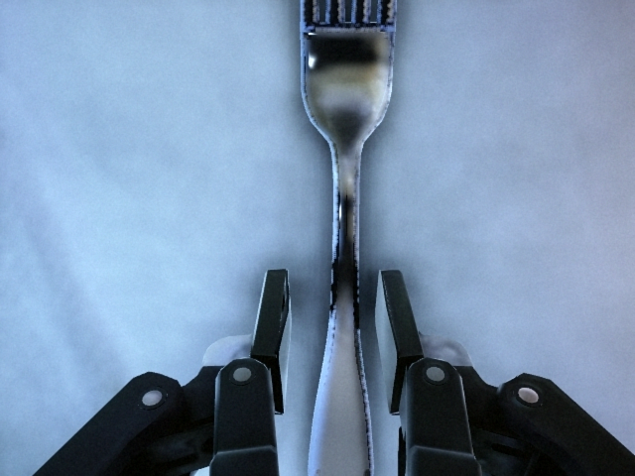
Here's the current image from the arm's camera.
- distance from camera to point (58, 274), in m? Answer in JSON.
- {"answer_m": 0.149}
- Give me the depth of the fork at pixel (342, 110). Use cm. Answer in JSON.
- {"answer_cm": 13.0}
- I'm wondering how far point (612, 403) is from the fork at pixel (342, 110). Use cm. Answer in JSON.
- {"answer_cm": 13.7}
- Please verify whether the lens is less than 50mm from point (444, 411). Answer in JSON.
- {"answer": false}
